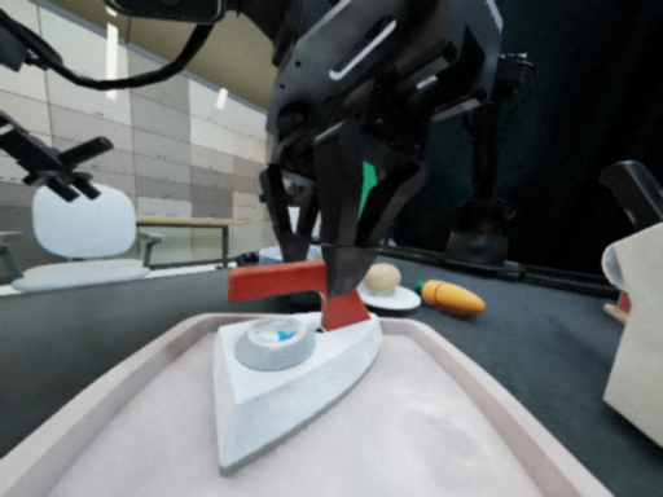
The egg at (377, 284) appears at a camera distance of 27 cm.
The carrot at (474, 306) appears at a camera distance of 22 cm.
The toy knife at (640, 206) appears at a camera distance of 12 cm.
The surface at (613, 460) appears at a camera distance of 10 cm.
